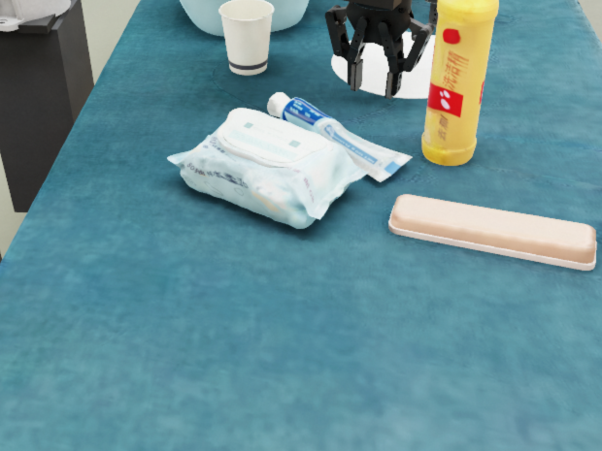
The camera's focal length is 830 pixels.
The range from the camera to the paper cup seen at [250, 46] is one thousand one hundred seven millimetres.
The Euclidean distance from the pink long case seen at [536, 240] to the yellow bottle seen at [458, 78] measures one hundred ninety-six millimetres.
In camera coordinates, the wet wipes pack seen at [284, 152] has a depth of eight hundred fifty-two millimetres.
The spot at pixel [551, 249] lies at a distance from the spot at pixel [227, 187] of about three hundred thirty millimetres.
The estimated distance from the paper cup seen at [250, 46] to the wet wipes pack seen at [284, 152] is three hundred eight millimetres.
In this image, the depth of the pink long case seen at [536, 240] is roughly eight hundred eleven millimetres.
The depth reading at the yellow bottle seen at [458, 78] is eight hundred eighty-eight millimetres.
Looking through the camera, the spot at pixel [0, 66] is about one thousand three hundred six millimetres away.
